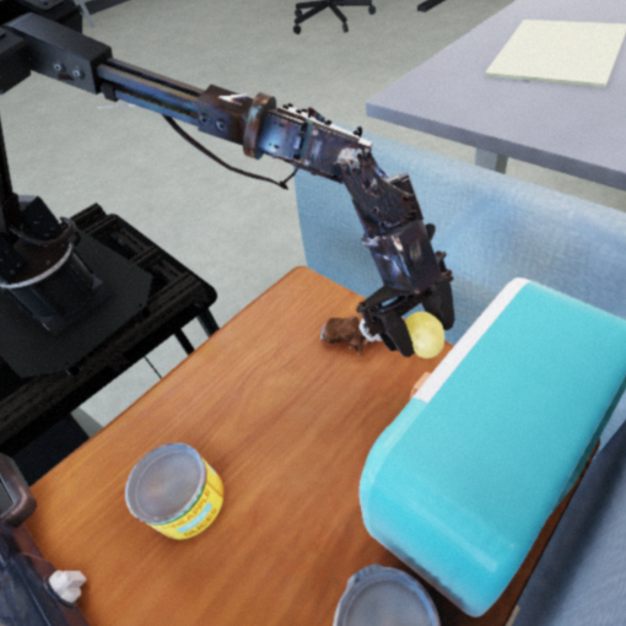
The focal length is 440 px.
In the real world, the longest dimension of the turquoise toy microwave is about 22 centimetres.
